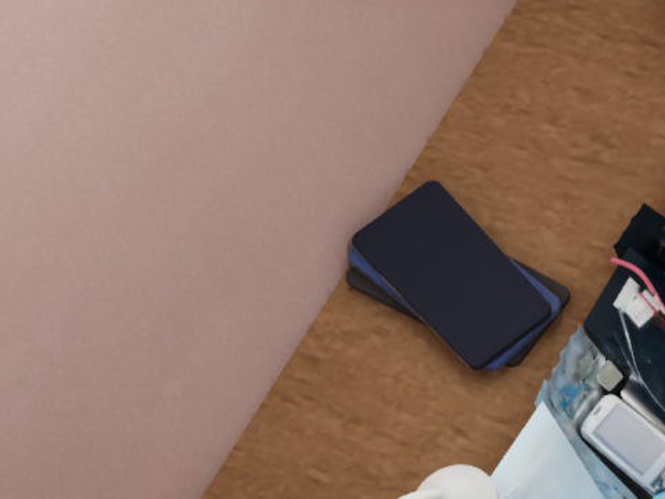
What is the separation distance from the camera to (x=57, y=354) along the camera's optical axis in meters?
1.822

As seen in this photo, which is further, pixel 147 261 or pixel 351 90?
pixel 351 90

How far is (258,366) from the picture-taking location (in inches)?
79.81

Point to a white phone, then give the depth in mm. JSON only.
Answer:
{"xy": [619, 442], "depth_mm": 1846}

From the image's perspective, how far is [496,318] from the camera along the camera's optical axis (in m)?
1.980

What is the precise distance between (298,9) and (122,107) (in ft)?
0.632

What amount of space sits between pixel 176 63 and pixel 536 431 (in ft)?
1.134

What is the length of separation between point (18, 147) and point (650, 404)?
46.2 cm

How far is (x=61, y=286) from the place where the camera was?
5.923 feet

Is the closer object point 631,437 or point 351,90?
point 631,437

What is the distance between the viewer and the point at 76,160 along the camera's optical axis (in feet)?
5.844

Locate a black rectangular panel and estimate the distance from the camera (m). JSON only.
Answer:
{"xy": [635, 325], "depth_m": 1.865}

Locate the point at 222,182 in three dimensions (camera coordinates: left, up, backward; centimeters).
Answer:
(7.7, 4.7, -192.3)

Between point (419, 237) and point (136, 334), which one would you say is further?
point (419, 237)

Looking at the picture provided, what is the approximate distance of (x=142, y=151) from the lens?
1.836 m

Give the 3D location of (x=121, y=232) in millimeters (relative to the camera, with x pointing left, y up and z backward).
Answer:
(142, 12, -1842)

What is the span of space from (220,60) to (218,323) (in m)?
0.203

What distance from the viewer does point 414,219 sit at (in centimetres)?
205.6

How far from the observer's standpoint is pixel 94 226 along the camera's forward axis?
181.7 cm
